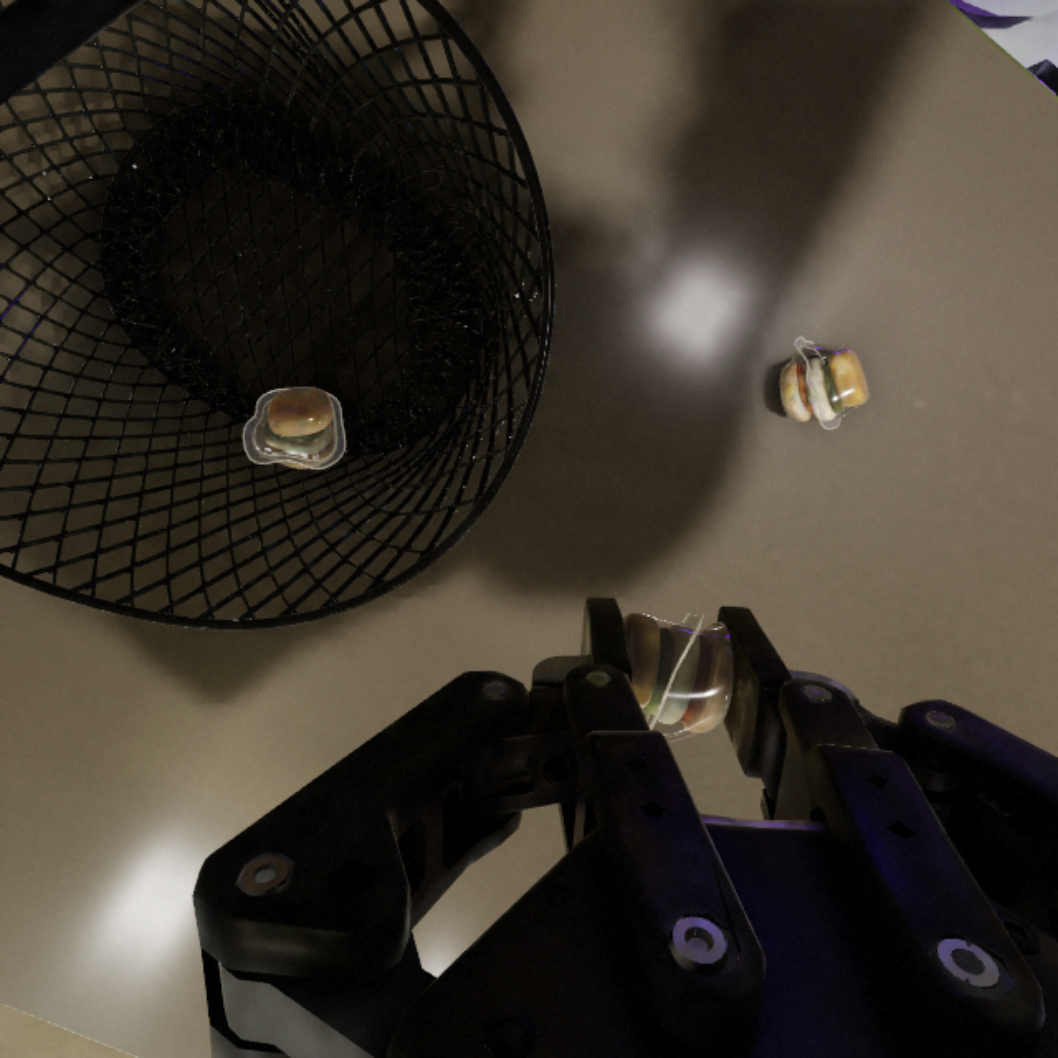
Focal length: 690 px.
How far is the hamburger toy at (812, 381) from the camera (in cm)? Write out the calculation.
Real size ≈ 3.3 cm
Endpoints: (780, 373), (869, 397)
Size in pixels = √((869 - 780)² + (397 - 373)²) = 92 px
Distance = focal length × real size / size in pixels = 690 × 3.3 / 92 = 24.8 cm
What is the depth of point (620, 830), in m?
0.080
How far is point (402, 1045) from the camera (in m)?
0.063
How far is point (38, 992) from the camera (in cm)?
38.8
